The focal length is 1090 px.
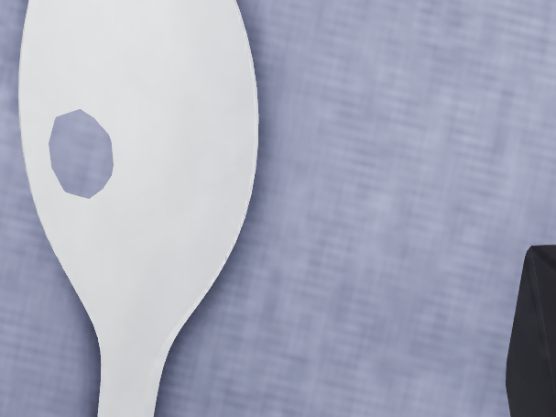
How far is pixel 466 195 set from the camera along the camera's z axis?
0.142 meters

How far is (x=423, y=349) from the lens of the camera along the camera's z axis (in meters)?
0.143

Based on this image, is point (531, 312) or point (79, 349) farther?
point (79, 349)

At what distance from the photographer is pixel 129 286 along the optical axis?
136 mm

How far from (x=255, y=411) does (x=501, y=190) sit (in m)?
0.043

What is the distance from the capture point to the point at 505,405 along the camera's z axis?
14.3 centimetres

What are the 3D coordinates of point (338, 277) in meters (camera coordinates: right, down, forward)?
(0.008, 0.009, 0.142)

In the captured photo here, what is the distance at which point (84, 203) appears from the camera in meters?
0.140

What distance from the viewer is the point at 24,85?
0.451ft

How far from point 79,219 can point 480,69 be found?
0.055 m

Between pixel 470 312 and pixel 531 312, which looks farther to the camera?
pixel 470 312

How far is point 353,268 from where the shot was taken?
0.142 metres

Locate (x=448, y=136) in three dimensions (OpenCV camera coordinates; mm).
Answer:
(22, -9, 142)

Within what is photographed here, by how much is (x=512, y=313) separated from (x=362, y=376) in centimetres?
2.1

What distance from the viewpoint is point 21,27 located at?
139 mm
